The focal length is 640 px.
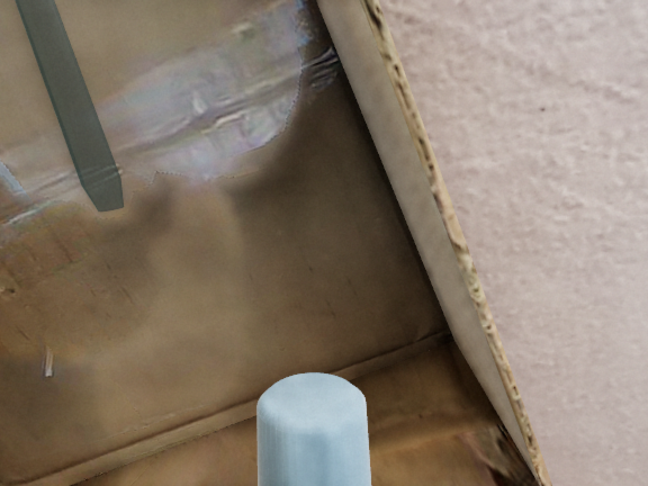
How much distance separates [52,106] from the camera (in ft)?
0.527

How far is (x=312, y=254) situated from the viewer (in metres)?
0.180

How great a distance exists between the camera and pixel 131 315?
187mm

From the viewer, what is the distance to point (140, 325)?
0.618 feet

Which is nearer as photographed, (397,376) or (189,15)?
(189,15)

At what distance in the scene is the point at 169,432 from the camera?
0.206 m

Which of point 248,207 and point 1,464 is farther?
point 1,464

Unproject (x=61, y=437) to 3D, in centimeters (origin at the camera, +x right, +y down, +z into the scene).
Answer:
(-8.4, 6.2, 20.6)

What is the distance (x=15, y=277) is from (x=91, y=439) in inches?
2.38

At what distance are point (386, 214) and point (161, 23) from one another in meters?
0.075

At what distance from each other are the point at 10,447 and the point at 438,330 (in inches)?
5.57

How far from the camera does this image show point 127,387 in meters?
0.198

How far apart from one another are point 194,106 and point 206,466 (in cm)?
10.7

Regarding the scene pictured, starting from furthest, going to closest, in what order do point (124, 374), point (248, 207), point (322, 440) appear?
point (124, 374) → point (248, 207) → point (322, 440)

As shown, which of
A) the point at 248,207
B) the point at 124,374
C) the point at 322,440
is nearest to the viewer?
the point at 322,440

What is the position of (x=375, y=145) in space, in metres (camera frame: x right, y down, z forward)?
(0.013, -0.025, 0.167)

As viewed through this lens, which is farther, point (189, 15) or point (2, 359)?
point (2, 359)

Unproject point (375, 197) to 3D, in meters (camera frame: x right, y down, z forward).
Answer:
(0.014, -0.012, 0.173)

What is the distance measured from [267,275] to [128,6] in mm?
78

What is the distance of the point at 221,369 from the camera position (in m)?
0.196

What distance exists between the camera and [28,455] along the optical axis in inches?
8.21

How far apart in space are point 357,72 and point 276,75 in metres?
0.031

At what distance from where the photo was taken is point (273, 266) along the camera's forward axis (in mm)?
181
